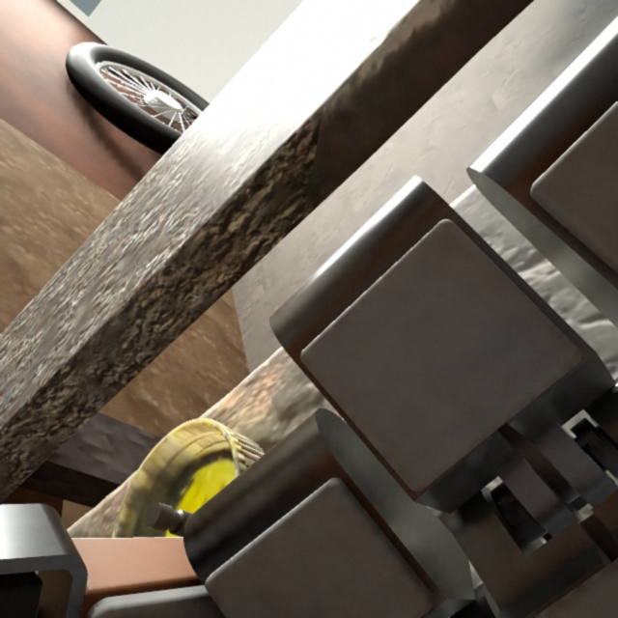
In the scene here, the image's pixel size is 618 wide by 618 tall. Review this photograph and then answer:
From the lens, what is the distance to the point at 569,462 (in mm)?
71

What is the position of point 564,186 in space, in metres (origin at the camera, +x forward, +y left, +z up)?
(0.060, -0.028, 0.013)

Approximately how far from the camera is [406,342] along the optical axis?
6.8 cm

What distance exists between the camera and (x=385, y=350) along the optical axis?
0.068m

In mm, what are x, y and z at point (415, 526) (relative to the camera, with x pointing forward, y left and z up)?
(83, -16, -33)

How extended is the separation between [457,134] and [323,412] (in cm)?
123.5

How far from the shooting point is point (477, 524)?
75 mm

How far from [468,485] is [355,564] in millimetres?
18

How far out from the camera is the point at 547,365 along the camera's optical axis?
0.063 m

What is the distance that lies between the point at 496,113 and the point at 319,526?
1232 millimetres

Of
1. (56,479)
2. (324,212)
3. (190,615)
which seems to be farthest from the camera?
(324,212)

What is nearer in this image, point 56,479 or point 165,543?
point 165,543

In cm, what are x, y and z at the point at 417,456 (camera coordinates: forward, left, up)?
(6.7, -1.3, -1.8)

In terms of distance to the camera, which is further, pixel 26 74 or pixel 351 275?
pixel 26 74

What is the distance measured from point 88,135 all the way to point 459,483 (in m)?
1.621

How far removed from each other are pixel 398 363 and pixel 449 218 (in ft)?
0.063

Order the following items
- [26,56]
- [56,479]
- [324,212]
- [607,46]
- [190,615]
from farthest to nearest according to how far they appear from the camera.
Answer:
[26,56]
[324,212]
[56,479]
[190,615]
[607,46]

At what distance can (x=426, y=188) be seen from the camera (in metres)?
0.071

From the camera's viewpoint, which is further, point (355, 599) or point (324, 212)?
point (324, 212)

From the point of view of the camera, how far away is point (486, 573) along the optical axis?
0.072 metres

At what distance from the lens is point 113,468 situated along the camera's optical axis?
0.589 metres

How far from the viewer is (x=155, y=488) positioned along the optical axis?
0.807ft

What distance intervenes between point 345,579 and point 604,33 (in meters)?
0.076
